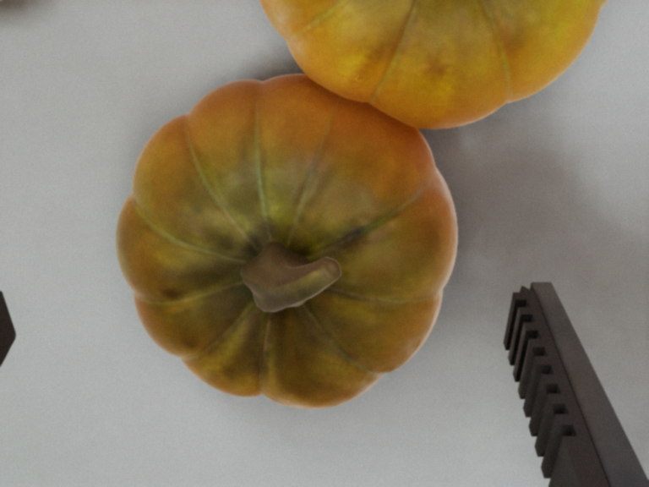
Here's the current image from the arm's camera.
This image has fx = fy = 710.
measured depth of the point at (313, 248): 15.2 centimetres
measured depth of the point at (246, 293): 15.8 centimetres
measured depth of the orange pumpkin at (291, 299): 13.7 centimetres
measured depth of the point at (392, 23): 13.6 centimetres
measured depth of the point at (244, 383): 16.4 centimetres
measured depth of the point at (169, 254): 15.2 centimetres
